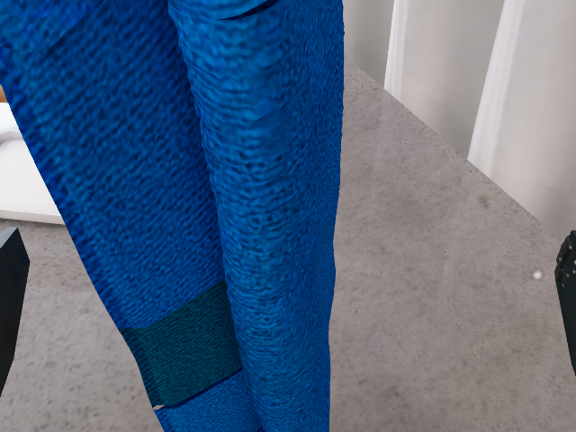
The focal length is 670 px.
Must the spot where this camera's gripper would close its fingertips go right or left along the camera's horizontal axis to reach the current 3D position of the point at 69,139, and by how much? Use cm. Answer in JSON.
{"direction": "left", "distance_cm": 4.5}

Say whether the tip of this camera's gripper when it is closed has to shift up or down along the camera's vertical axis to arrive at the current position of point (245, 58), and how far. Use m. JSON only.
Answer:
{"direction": "up", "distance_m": 0.032}

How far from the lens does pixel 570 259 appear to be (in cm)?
10.4

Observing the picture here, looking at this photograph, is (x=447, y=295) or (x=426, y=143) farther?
(x=426, y=143)

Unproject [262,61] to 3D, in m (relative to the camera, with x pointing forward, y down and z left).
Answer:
(0.117, -0.027, 0.004)

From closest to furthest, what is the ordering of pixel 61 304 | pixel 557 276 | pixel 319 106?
pixel 557 276
pixel 319 106
pixel 61 304

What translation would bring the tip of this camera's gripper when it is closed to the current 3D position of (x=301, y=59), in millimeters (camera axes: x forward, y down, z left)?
(20, -36, -2)

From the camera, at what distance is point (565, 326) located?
4.15 inches

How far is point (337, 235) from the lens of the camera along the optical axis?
0.523 m

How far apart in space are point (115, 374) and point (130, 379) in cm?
1.0

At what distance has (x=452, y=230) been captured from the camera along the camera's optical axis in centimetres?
52.8

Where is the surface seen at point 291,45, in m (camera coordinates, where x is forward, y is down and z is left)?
(0.123, -0.031, -0.001)

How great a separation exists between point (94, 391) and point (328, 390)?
0.602ft

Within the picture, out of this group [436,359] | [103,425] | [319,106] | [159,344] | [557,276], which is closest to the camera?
[557,276]

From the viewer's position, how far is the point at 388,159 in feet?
1.955

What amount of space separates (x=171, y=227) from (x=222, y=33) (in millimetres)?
71

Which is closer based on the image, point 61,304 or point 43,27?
point 43,27

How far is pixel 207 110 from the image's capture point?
0.126 metres

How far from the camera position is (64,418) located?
0.403m

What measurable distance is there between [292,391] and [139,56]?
132 millimetres

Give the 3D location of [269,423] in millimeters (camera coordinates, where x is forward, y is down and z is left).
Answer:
(241, 75, 7)

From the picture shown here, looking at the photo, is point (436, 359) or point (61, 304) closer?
point (436, 359)

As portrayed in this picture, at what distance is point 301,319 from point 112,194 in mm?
74

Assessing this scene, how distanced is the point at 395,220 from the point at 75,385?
0.268m

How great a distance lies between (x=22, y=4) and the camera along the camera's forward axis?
0.116 metres

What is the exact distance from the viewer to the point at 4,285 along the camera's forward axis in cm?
10.1

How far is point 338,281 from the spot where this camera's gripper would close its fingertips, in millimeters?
381
